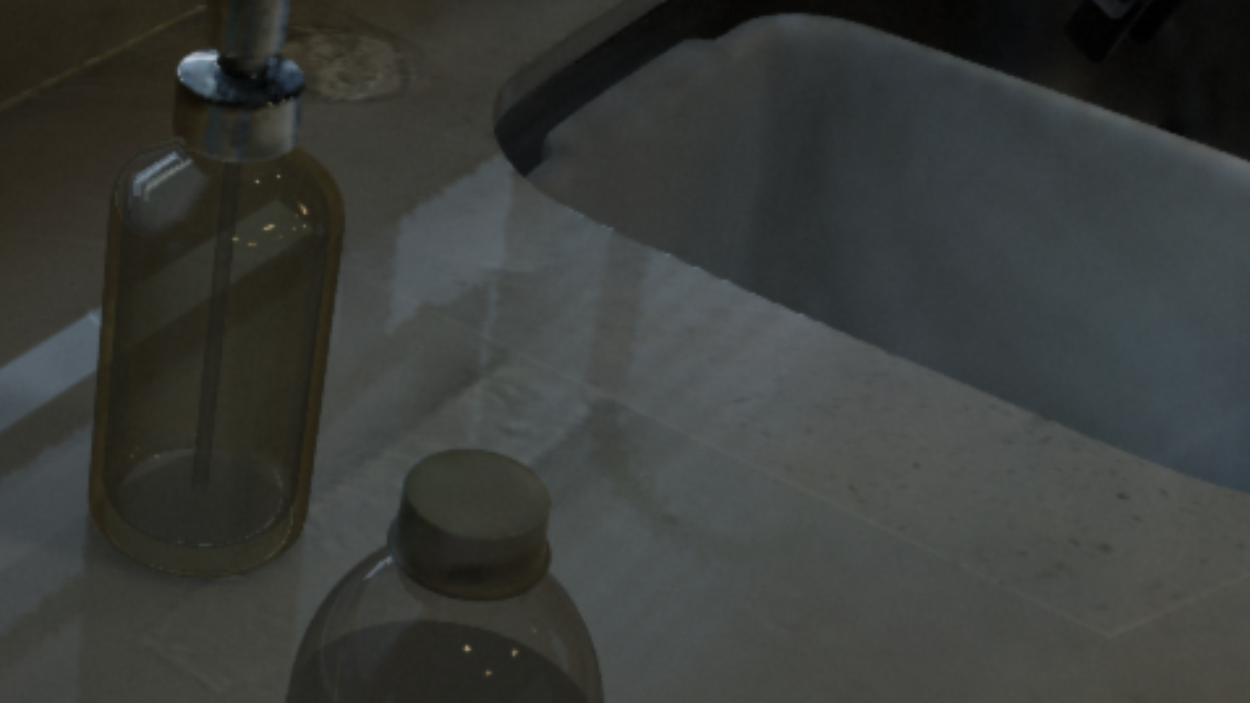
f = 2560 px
width of the soap dispenser bottle at pixel [234, 288], in cm?
6.7 centimeters
Work out how far the soap dispenser bottle at pixel [234, 288] is from the camera's viewpoint. Answer in cm.
71.4 centimeters
